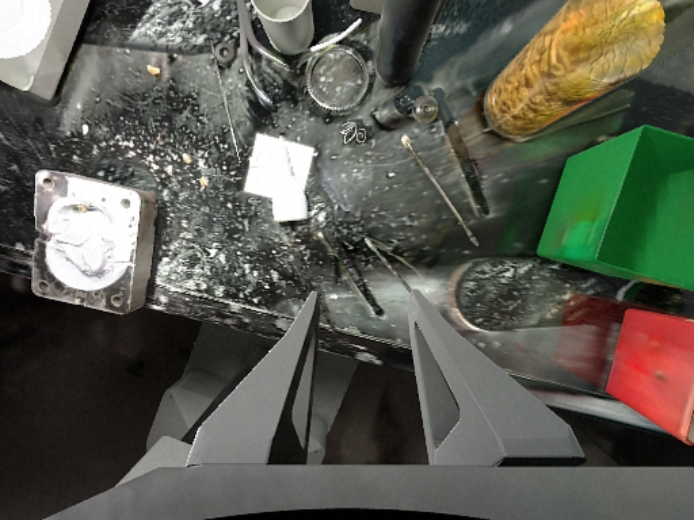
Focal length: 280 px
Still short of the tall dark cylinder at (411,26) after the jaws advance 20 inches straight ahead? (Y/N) N.
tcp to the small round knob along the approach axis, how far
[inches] 10.6
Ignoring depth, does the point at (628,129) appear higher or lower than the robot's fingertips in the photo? Higher.
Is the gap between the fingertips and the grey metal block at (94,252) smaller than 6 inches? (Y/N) N.
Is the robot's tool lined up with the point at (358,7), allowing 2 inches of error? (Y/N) N.
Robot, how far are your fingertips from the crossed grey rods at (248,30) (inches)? 13.9
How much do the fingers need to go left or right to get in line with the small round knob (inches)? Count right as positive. 3.2
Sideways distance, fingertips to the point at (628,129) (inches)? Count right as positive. 12.9
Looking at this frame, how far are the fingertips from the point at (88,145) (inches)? 16.1
